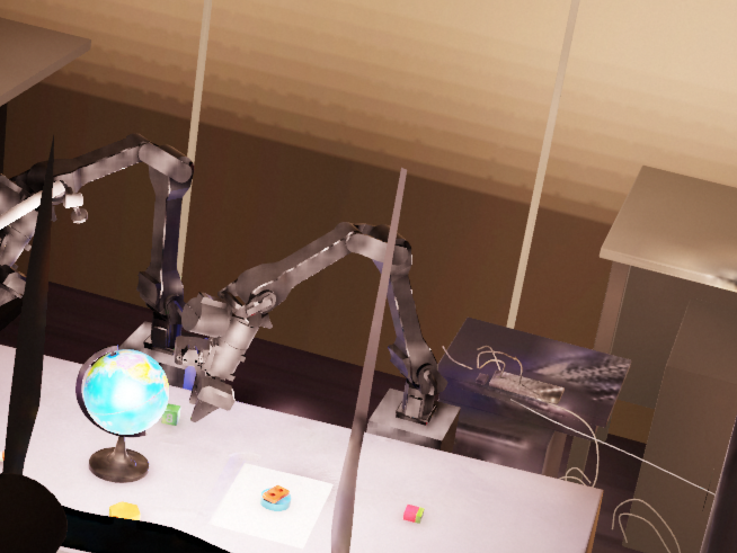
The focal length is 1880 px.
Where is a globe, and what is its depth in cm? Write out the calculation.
Location: (133, 407)
Edge pixels: (98, 477), (133, 350)
Size in the image = √((133 - 98)² + (477 - 350)²) = 132 px
Actual size ≈ 22.6 cm
Depth = focal length · actual size / size in the image = 1880 · 22.6 / 132 = 321.9 cm
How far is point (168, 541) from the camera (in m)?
2.692
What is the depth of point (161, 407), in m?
3.063
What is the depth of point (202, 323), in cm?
310.6
